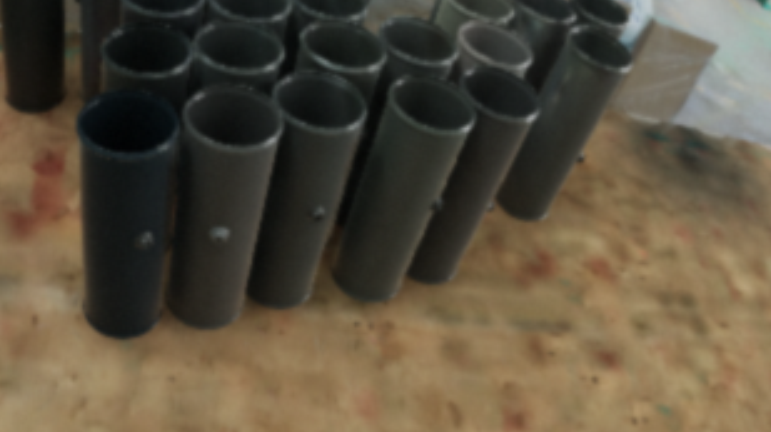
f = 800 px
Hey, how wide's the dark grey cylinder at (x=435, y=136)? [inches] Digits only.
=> 3.5
